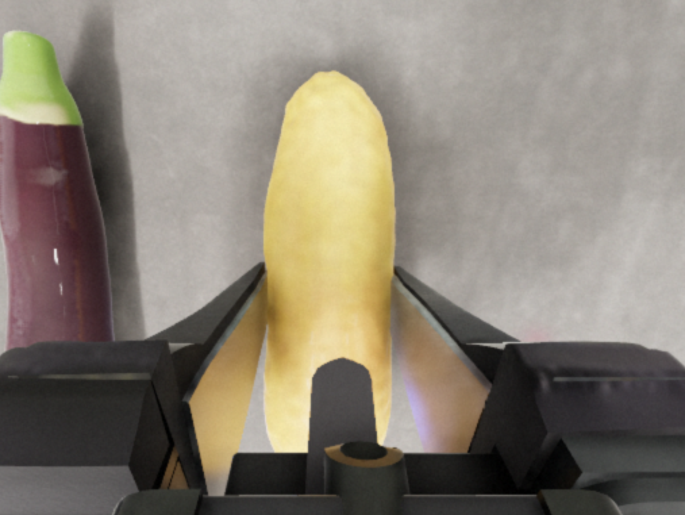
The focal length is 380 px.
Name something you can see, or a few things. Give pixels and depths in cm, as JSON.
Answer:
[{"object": "purple eggplant vegetable", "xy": [54, 271], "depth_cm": 13.4}]

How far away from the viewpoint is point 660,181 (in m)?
0.137

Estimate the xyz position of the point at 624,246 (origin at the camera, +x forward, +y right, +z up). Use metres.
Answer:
(0.142, 0.101, 0.004)

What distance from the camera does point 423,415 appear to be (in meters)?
0.100

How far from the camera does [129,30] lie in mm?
146

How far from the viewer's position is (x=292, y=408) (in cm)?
11.4

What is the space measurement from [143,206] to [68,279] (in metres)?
0.042

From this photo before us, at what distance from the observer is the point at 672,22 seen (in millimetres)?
128

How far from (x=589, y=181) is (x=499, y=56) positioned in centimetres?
5.4

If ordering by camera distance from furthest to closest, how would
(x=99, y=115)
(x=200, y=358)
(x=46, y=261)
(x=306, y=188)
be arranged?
1. (x=99, y=115)
2. (x=46, y=261)
3. (x=306, y=188)
4. (x=200, y=358)

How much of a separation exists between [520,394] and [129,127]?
0.551 ft

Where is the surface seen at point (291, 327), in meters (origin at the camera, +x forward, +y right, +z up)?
(0.113, -0.016, -0.021)

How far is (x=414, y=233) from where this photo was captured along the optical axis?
0.149 meters

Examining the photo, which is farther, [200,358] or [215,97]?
[215,97]

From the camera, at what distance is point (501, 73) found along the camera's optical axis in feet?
0.445

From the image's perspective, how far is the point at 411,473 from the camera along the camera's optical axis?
0.063 meters

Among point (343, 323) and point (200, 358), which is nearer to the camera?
point (200, 358)

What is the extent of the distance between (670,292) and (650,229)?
0.082 ft
